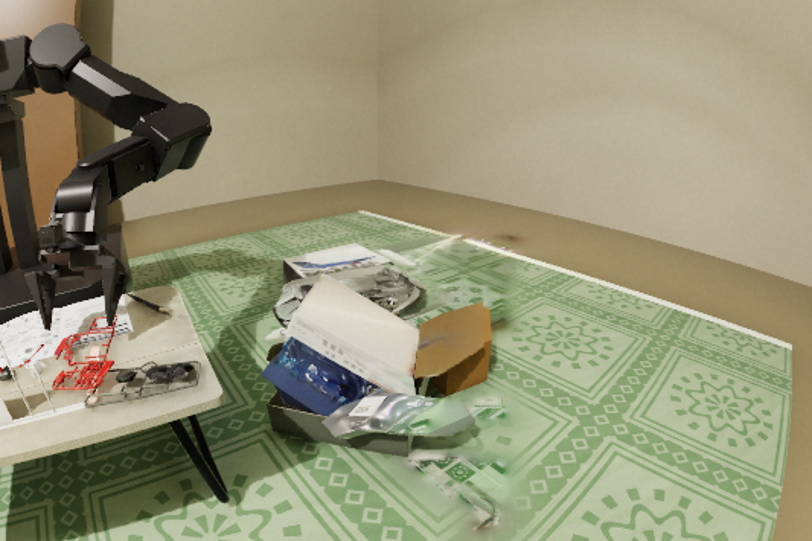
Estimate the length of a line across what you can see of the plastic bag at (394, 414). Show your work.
Physical span: about 21.7 cm
Edge pixels: (327, 416), (470, 412)
Apparent span = sqrt((470 - 327)^2 + (416 - 412)^2) = 143 px
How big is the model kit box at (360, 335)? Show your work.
Physical span: about 21.3 cm
Edge pixels: (302, 301), (414, 367)
Apparent span = sqrt((414 - 302)^2 + (367 - 301)^2) = 130 px
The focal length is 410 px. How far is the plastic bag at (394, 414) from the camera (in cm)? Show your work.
Depth = focal length * physical span / apparent span = 410 * 21.7 / 143 = 62.2 cm
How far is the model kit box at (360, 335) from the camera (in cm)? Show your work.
Depth = focal length * physical span / apparent span = 410 * 21.3 / 130 = 67.2 cm
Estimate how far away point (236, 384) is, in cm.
75.6
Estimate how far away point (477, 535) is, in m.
0.448
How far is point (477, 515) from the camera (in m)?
0.480
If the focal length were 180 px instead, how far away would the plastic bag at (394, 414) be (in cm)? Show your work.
Depth = focal length * physical span / apparent span = 180 * 21.7 / 143 = 27.3 cm
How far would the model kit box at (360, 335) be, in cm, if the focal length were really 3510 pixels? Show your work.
Depth = focal length * physical span / apparent span = 3510 * 21.3 / 130 = 575.1 cm
